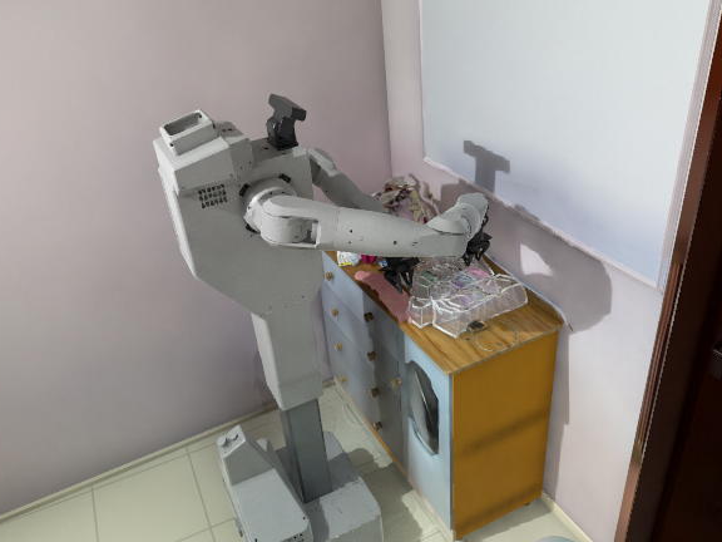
the dresser bottom drawer near (360,395) camera range (metres):
2.9
the dresser door near (433,477) camera range (metres):
2.4
Euclidean the dresser bottom drawer near (360,395)–the clear organizer near (464,311) (metres):
1.0
estimated depth of the clear organizer near (464,311) (metres):
2.1
depth at pixel (559,119) (metres):
1.9
pixel (153,261) vs pixel (623,89) closest:
pixel (623,89)
